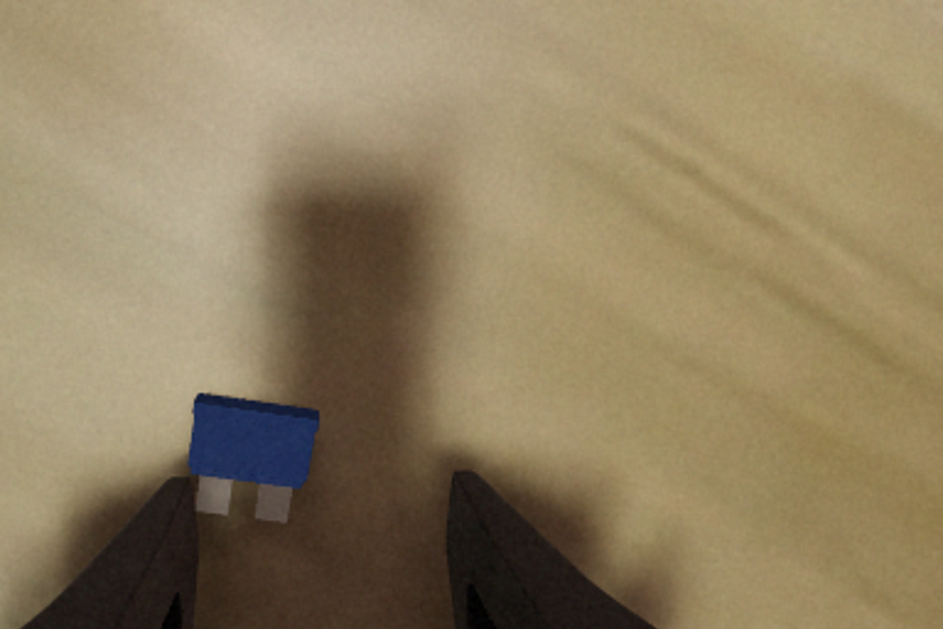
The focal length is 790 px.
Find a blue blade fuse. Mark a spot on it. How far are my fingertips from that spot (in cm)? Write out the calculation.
Where the fingertips would meet: pixel (323, 508), depth ≈ 10.9 cm
Blue blade fuse: pixel (278, 453), depth ≈ 11.6 cm
Ahead = object depth - fingertip depth = 11.6 - 10.9 = 0.7 cm
Right of the fingertips ≈ -0.7 cm
Down from the fingertips ≈ -0.6 cm
Distance = √(ahead² + right² + down²) = √(0.7² + (-0.7)² + (-0.6)²) = 1.2 cm
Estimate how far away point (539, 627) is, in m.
0.07
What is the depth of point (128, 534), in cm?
8.6
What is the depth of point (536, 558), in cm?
8.1
